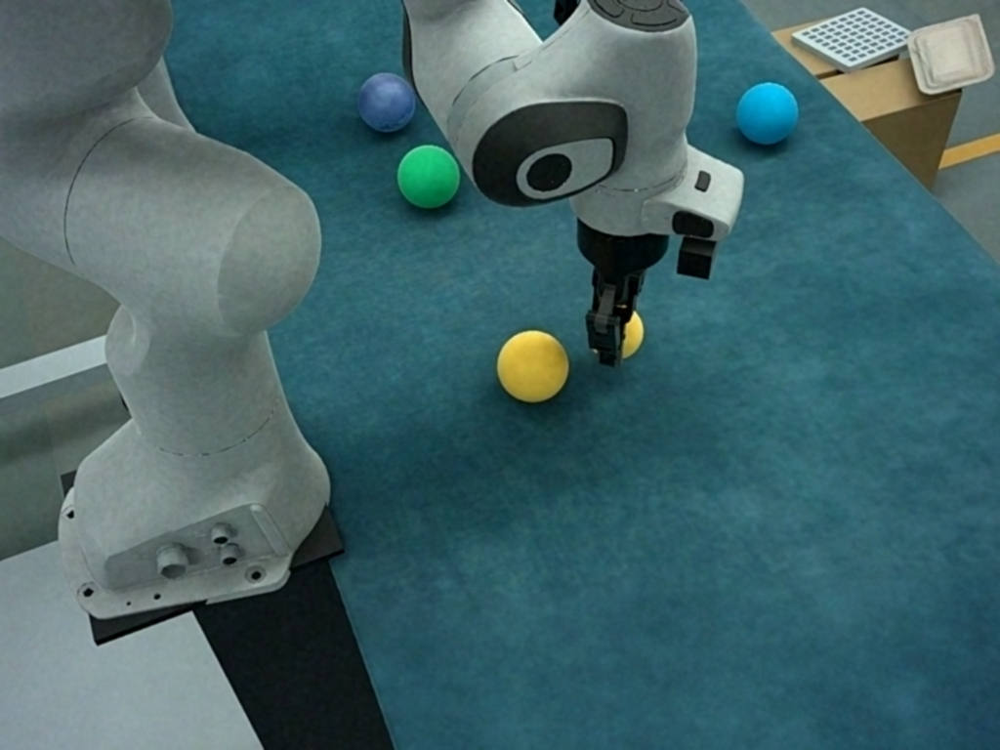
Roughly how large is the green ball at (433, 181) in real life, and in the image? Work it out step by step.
Physical size: about 6.4 cm
Opposite edges: (406, 154), (451, 199)
Size in pixels = sqrt((451 - 406)^2 + (199 - 154)^2) = 64 px
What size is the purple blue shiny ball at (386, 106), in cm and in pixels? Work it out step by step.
Physical size: about 6.2 cm
Opposite edges: (386, 73), (386, 131)
Size in pixels = 131 - 73 = 58 px
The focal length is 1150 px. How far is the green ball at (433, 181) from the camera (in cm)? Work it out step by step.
Depth = focal length * physical size / size in pixels = 1150 * 6.4 / 64 = 115.0 cm
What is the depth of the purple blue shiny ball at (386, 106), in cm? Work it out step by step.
Depth = focal length * physical size / size in pixels = 1150 * 6.2 / 58 = 122.9 cm
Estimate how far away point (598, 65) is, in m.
0.76
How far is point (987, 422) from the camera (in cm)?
99.3
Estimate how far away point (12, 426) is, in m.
1.96
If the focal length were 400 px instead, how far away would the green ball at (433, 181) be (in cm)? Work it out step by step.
Depth = focal length * physical size / size in pixels = 400 * 6.4 / 64 = 40.0 cm
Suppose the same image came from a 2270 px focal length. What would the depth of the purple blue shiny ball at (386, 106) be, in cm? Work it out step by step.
Depth = focal length * physical size / size in pixels = 2270 * 6.2 / 58 = 242.7 cm
